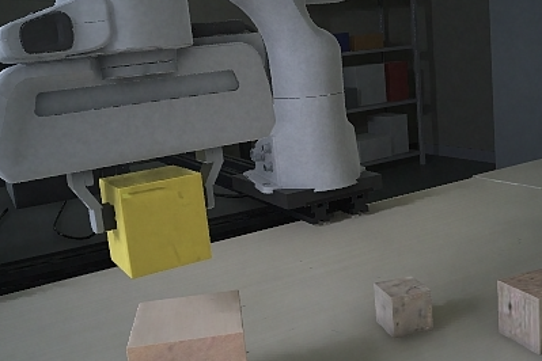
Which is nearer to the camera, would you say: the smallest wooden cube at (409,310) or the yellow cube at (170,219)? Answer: the yellow cube
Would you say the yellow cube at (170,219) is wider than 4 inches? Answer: no
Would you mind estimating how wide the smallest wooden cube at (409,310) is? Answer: 2.1 inches
